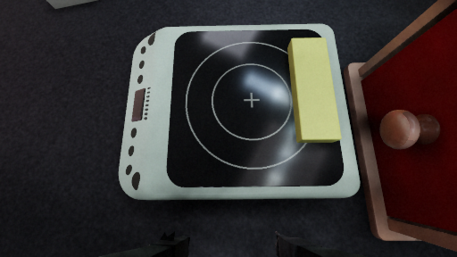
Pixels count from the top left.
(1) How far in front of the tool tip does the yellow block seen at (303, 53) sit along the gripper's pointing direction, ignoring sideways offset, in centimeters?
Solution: ~1.3cm
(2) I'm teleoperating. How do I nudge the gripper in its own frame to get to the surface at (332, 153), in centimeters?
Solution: right by 7.1cm, then up by 5.4cm, then forward by 0.8cm
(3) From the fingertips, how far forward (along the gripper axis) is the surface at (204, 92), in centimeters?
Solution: ~2.0cm
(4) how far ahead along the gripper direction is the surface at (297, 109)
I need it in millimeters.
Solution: ~6mm
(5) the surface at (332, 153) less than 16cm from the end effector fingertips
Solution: yes
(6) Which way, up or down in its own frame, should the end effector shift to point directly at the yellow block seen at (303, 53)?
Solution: up
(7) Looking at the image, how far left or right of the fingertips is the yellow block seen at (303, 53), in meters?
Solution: right by 0.053m
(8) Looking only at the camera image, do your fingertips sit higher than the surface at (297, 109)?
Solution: no
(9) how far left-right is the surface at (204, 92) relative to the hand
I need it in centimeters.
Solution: left by 2.0cm
